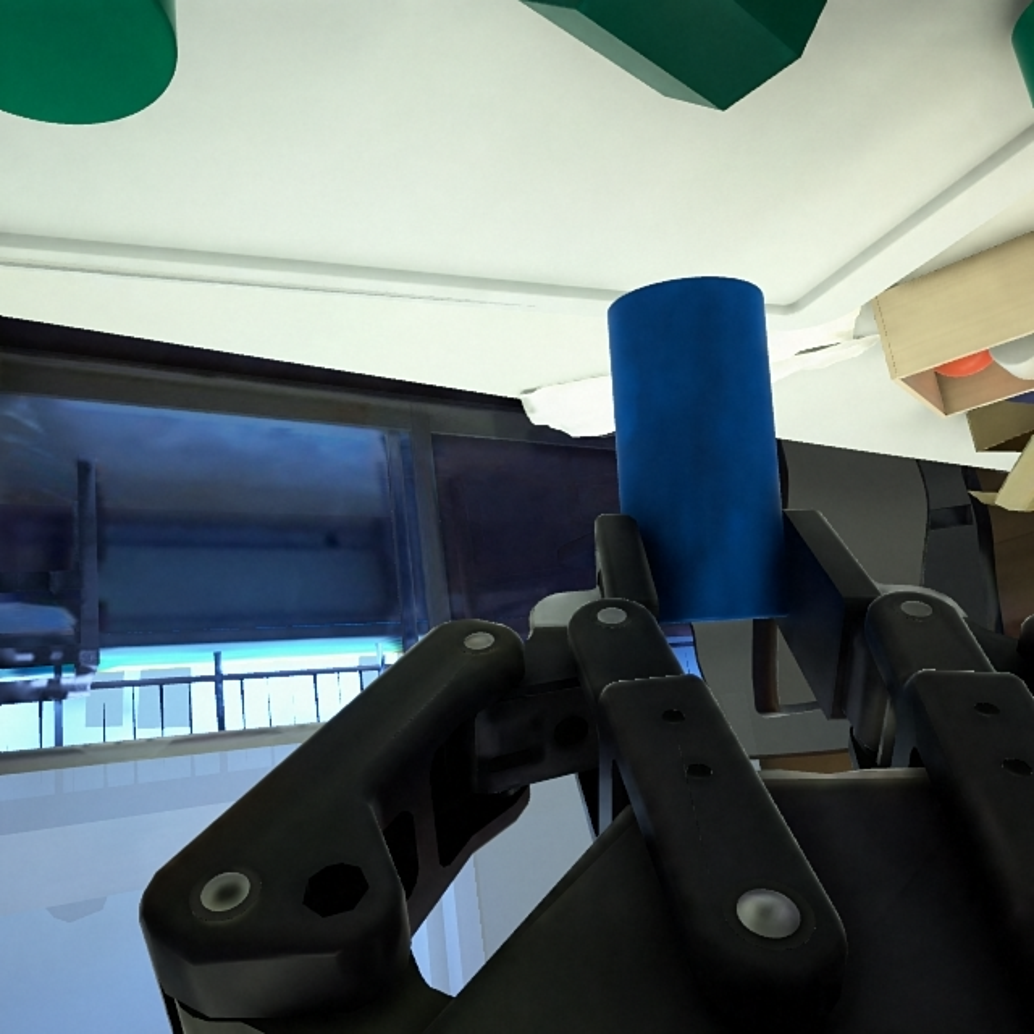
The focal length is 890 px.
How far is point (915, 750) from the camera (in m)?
0.099
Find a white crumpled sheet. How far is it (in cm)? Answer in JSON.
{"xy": [593, 398], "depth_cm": 68.8}
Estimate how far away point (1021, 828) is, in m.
0.078
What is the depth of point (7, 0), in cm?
9.6
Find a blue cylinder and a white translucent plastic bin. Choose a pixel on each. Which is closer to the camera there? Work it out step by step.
Blue cylinder: pixel (710, 461), depth: about 15.3 cm
White translucent plastic bin: pixel (88, 267), depth: about 24.7 cm
Compare the depths: 15.3 < 24.7
Closer: blue cylinder
